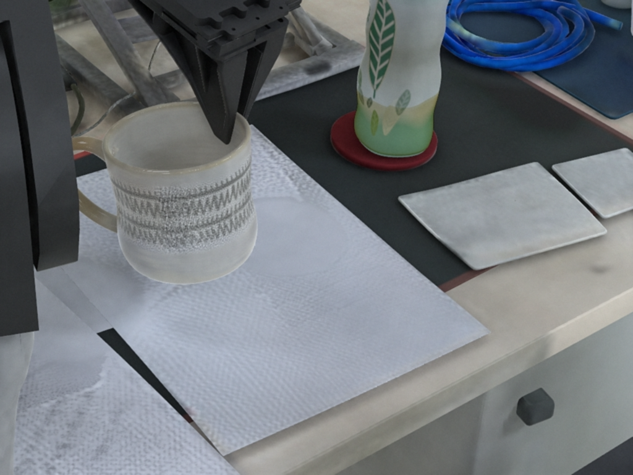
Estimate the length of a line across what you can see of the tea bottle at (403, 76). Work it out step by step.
Real size ≈ 6.3 cm
Edges: (358, 72), (440, 80)
Apparent size = √((440 − 358)² + (80 − 72)²) = 82 px
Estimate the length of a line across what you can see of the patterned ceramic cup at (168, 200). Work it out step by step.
Real size ≈ 11.6 cm
Edges: (158, 105), (177, 283)
Apparent size = √((177 − 158)² + (283 − 105)²) = 179 px
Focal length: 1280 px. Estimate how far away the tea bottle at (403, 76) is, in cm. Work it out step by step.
Depth = focal length × real size / apparent size = 1280 × 6.3 / 82 = 98.3 cm
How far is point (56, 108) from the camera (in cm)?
29.7
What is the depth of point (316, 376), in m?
0.80
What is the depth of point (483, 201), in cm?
97.2
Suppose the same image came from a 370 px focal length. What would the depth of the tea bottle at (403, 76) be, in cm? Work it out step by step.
Depth = focal length × real size / apparent size = 370 × 6.3 / 82 = 28.4 cm
